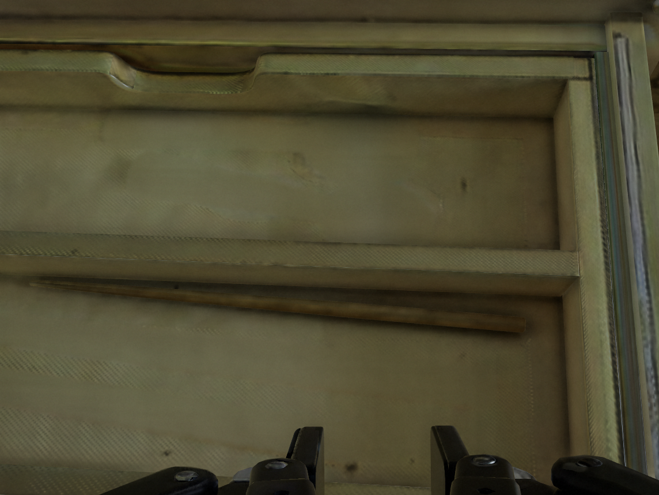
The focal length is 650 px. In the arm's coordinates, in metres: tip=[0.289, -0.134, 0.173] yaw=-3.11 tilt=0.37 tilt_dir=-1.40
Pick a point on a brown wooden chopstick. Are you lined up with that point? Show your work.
Brown wooden chopstick: pixel (263, 303)
Going straight down, the gripper lands at: (385, 473)
Offset right in the image ≈ -0.055 m
Offset up in the image ≈ 0.074 m
Image right, in the arm's axes = (cos(yaw), sin(yaw)) = (cos(-3.11), sin(-3.11)) = (-1.000, -0.032)
Image up, in the arm's axes = (-sin(yaw), cos(yaw)) = (0.032, -1.000)
Move = offset right * image right + offset up * image up = -0.055 * (-1.000, -0.032) + 0.074 * (0.032, -1.000) = (0.057, -0.072) m
Goal = tip + move = (0.289, -0.134) + (0.057, -0.072) = (0.346, -0.206) m
Distance to move = sqrt(0.057^2 + (-0.072)^2) = 0.092 m
Lined up (within 0.02 m)? 0.092 >= 0.02, so no
